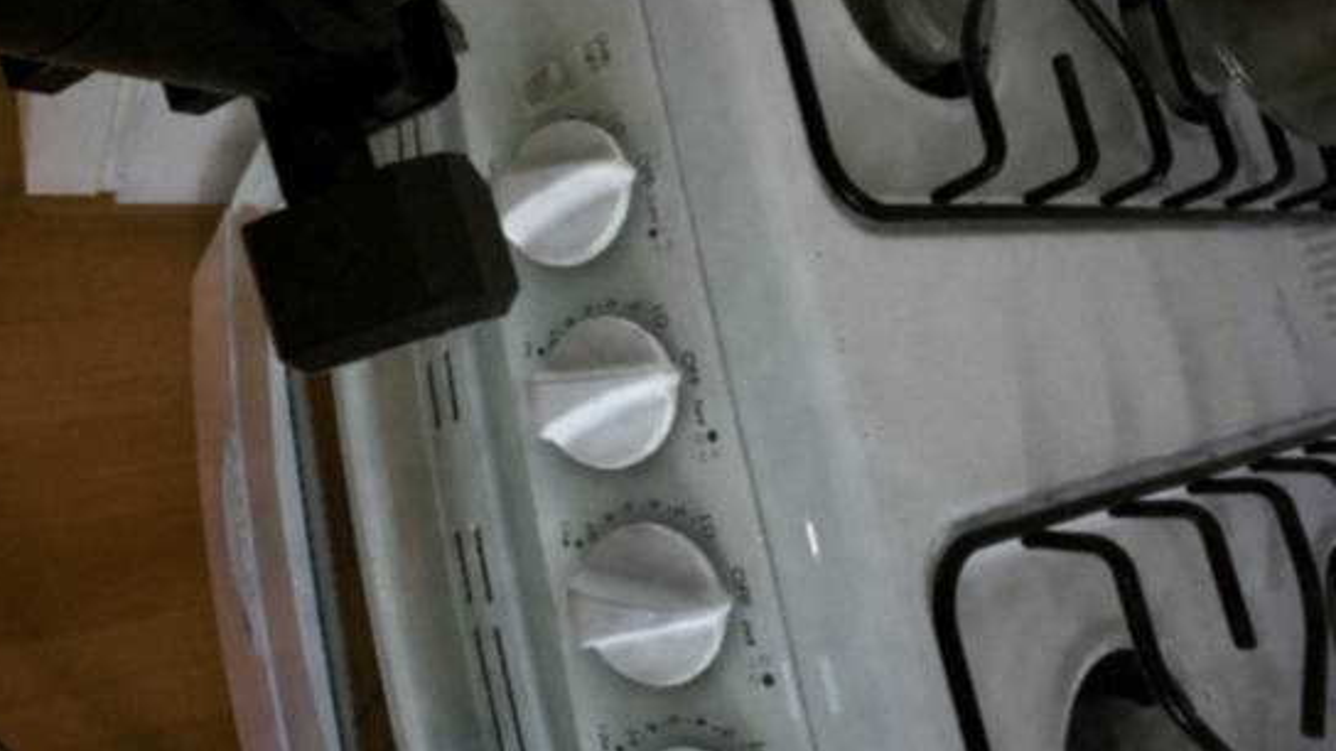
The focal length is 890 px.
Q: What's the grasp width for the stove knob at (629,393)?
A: ~5.1 centimeters
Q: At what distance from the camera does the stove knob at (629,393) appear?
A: ~28.1 centimeters
